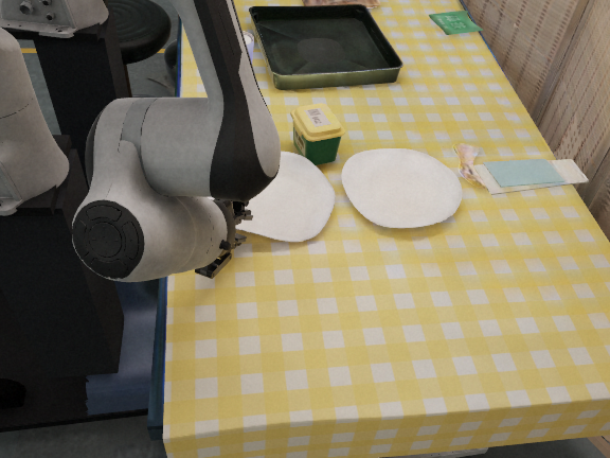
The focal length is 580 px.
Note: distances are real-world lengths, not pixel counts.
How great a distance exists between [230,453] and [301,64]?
80.4 centimetres

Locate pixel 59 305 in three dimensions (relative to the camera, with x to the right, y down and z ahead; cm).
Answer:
(-44.2, 13.9, 109.0)

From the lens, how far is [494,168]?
103.6cm

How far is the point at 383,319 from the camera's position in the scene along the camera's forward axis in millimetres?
802

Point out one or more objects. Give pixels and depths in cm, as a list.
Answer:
- white plate (410, 189): 98.7 cm
- black tray (286, 33): 131.0 cm
- green flat packet (447, 23): 139.6 cm

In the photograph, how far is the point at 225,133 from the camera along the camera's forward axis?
20.51 inches

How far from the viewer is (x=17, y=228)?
3.074 feet

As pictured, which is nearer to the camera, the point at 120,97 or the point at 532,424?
the point at 532,424

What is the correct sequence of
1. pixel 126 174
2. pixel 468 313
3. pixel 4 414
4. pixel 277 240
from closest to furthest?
1. pixel 126 174
2. pixel 468 313
3. pixel 277 240
4. pixel 4 414

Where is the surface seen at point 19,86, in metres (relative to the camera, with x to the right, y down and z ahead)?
(-0.381, -0.191, 0.810)

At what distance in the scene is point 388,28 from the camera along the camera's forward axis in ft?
4.50

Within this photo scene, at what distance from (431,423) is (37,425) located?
101.4cm

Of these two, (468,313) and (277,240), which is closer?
(468,313)

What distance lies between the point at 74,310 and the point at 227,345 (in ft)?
1.55

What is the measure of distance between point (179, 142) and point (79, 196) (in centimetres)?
55.6

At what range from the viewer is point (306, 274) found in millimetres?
848

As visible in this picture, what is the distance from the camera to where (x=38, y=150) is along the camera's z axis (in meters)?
0.88

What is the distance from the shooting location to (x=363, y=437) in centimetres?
73.9
